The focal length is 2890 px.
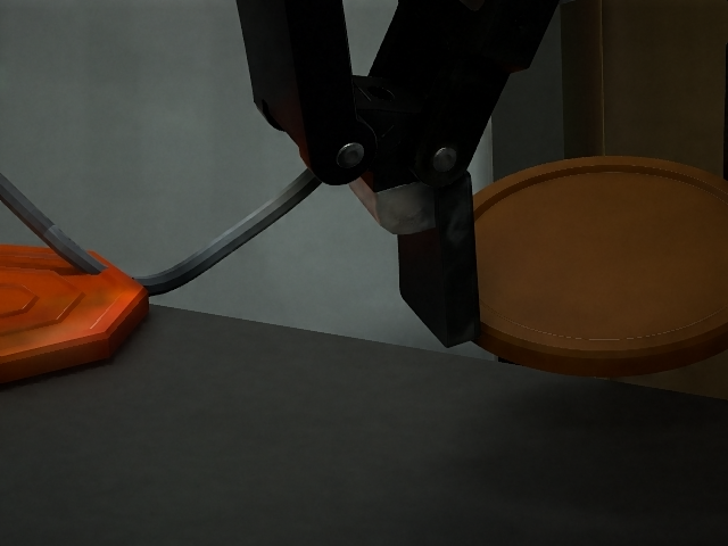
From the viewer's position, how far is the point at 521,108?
2.31 m

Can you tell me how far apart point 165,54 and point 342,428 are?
929mm

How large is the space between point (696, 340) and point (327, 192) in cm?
98.1

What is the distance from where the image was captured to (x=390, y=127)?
1.686 ft

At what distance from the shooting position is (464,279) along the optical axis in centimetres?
53.5

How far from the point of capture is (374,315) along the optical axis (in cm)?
153.8

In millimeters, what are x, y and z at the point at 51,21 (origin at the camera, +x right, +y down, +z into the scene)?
(-160, -129, 1479)

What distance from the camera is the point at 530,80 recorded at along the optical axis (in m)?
2.30

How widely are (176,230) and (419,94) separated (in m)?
1.00

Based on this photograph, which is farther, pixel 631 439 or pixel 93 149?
pixel 93 149

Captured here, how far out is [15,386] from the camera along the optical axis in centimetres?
59.5

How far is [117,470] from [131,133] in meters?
0.95

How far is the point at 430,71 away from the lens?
1.742ft

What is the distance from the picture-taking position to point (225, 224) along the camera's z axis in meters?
1.52

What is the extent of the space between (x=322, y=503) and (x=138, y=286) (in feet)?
0.34

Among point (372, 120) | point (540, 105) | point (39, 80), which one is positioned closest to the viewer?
point (372, 120)

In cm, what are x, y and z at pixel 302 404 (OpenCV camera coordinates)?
(-1.3, 2.6, 58.3)

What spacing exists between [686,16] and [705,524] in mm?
1108

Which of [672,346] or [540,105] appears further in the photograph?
[540,105]

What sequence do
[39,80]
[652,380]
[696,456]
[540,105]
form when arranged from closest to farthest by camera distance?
1. [696,456]
2. [39,80]
3. [652,380]
4. [540,105]

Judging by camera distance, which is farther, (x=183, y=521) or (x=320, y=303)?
(x=320, y=303)

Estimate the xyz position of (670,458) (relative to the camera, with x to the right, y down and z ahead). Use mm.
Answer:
(59, 36, 555)

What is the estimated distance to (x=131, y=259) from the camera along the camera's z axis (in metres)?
1.53
